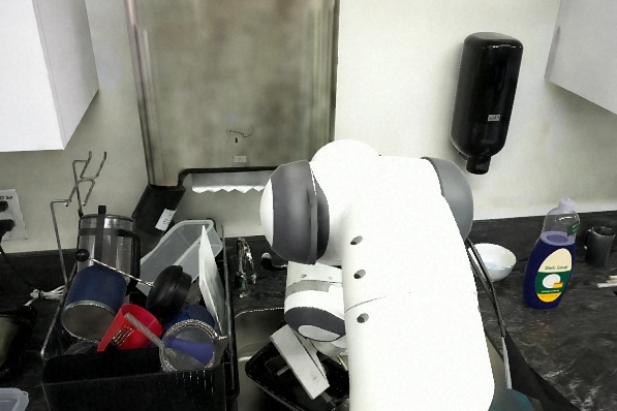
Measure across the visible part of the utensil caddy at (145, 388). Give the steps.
Real size ≈ 25.6 cm
Endpoints: (46, 399), (225, 381)
Apparent size = sqrt((225 - 46)^2 + (399 - 381)^2) = 180 px
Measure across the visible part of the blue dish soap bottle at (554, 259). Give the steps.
Real size ≈ 10.0 cm
Endpoints: (531, 252), (573, 266)
Apparent size = sqrt((573 - 531)^2 + (266 - 252)^2) = 44 px
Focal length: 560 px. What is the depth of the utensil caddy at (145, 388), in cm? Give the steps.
Depth = focal length * real size / apparent size = 560 * 25.6 / 180 = 79.6 cm
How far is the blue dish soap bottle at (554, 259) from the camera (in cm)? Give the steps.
Depth = focal length * real size / apparent size = 560 * 10.0 / 44 = 127.3 cm
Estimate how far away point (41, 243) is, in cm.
120.3
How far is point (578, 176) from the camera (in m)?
1.409
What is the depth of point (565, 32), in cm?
116.9
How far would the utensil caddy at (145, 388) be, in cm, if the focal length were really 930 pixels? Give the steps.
Depth = focal length * real size / apparent size = 930 * 25.6 / 180 = 132.3 cm
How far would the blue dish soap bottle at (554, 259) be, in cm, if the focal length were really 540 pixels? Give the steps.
Depth = focal length * real size / apparent size = 540 * 10.0 / 44 = 122.7 cm
